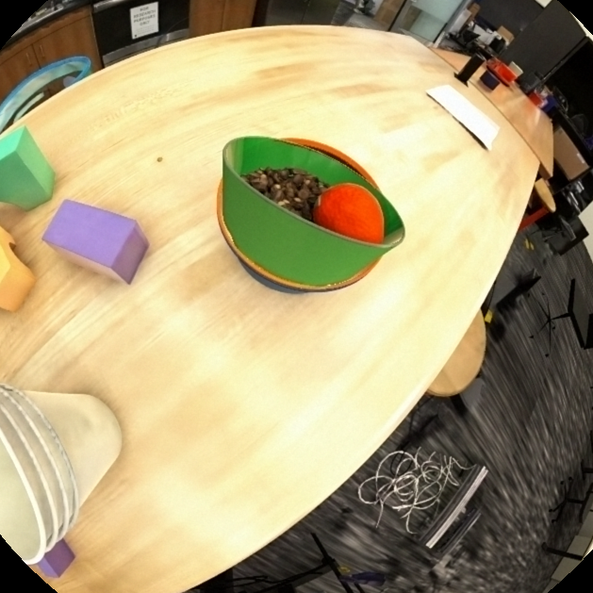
(1) Please identify which of the orange arch block seen at (8, 289) and pixel (379, 123) is nearest the camera.
Solution: orange arch block seen at (8, 289)
(2) What is the distance between the camera and pixel (92, 89) in cm?
Solution: 20.9
(3) camera to the purple rectangular block seen at (91, 240) longer than camera to the green bowl seen at (257, 220)? Reply YES or NO.
Solution: YES
(4) Quick one: depth of pixel (82, 84) in cm?
Solution: 20.7
(5) Estimate, in the real 3D scene, the distance from the white container seen at (48, 440) to pixel (92, 89). Report lengths in cm.
Solution: 41.2
(6) At what distance from the camera does the large green arch block seen at (27, 180) appear in cm?
Solution: 13.3
(7) From where this photo was taken, how far away is the white paper sheet seen at (482, 129) in cm?
Solution: 39.7
(8) What is the Euclidean distance between the orange arch block seen at (8, 289) and pixel (82, 84) in cm?
Solution: 32.3
